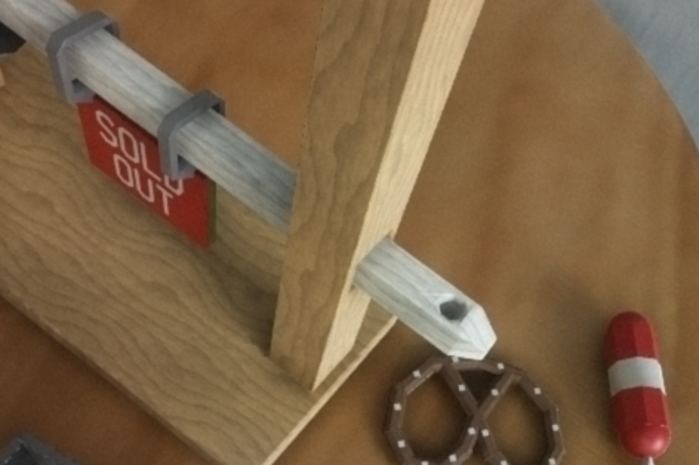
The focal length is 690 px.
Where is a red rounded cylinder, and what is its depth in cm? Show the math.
Location: (622, 351)
Edges: (613, 407), (666, 398)
Size in the image = sqrt((666 - 613)**2 + (407 - 398)**2) = 54 px
Real size ~ 2.3 cm
Depth = focal length * real size / size in the image = 690 * 2.3 / 54 = 29.4 cm
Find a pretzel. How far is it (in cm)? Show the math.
Location: (548, 409)
Edges: (386, 409), (561, 430)
Size in the image = sqrt((561 - 386)**2 + (430 - 409)**2) = 176 px
Real size ~ 7.7 cm
Depth = focal length * real size / size in the image = 690 * 7.7 / 176 = 30.2 cm
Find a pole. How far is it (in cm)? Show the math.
Location: (465, 333)
Edges: (408, 326), (444, 279)
Size in the image = sqrt((444 - 408)**2 + (326 - 279)**2) = 59 px
Real size ~ 1.8 cm
Depth = focal length * real size / size in the image = 690 * 1.8 / 59 = 21.1 cm
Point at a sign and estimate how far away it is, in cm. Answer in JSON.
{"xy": [150, 184], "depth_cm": 24.9}
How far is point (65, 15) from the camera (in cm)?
21.5
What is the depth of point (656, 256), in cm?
37.2
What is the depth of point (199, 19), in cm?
36.6
